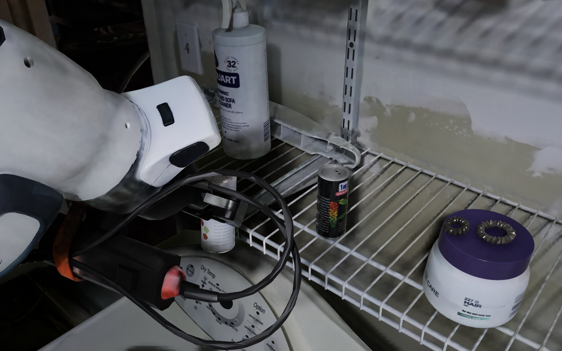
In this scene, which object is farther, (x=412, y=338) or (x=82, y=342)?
(x=412, y=338)

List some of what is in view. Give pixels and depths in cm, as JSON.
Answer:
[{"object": "plastic strip", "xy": [286, 119], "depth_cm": 86.8}, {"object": "white jar", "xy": [470, 296], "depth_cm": 48.6}, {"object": "black can", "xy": [338, 187], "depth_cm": 59.4}, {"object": "white bottle", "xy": [233, 62], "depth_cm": 72.4}]

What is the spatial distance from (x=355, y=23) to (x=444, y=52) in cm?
14.7

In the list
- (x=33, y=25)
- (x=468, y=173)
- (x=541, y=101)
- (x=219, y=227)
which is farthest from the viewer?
(x=33, y=25)

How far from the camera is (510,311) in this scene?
49.7 centimetres

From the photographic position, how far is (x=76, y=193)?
342 millimetres

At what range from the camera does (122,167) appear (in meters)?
0.344

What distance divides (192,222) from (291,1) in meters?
0.766

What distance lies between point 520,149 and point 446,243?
0.293 metres

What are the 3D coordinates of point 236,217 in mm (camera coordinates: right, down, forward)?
(-42, 40, 466)

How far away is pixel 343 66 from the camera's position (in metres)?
0.845

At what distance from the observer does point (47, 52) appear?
0.285m

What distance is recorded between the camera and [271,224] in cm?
117.1

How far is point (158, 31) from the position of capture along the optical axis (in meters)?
1.130

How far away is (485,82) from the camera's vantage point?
0.696 meters

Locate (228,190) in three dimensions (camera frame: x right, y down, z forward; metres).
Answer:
(-0.042, 0.012, 0.392)

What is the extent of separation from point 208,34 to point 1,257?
80.7 centimetres

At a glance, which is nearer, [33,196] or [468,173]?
[33,196]
